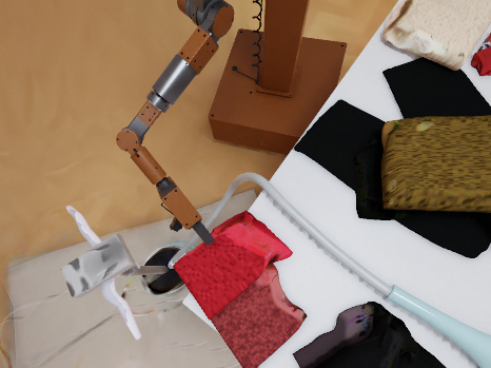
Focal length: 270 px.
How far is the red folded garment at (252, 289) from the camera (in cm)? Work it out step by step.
Real span ≈ 30.0 cm
Edges: (212, 231), (287, 339)
Span in the image = √((287 - 212)² + (339 - 231)²) = 131 px
Depth = focal length · real span / span in the image = 270 · 30.0 / 131 = 61.8 cm
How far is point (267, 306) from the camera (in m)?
0.63
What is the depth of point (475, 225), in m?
0.63
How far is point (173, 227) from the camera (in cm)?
64.3
